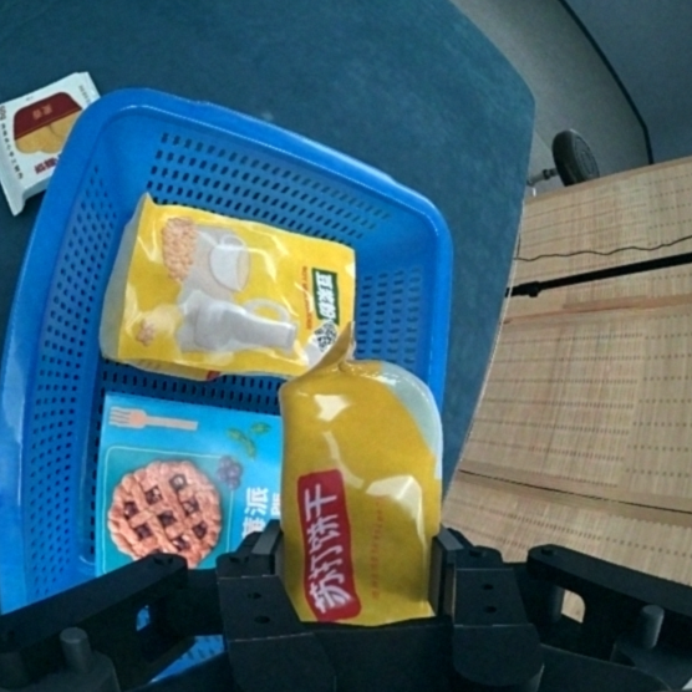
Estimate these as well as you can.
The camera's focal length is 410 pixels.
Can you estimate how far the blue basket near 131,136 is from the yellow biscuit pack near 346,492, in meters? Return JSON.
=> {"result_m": 0.226}
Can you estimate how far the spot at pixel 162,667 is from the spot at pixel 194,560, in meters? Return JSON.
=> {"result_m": 0.181}
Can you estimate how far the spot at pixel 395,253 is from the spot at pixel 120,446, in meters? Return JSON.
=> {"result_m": 0.242}
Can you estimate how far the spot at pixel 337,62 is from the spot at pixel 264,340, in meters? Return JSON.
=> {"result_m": 0.345}
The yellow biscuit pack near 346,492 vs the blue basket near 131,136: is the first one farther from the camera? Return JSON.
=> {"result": false}
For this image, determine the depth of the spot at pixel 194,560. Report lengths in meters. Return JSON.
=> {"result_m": 0.227}
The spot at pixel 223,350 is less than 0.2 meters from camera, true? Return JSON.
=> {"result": false}
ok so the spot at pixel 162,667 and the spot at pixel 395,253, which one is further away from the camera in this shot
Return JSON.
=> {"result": "spot at pixel 395,253"}
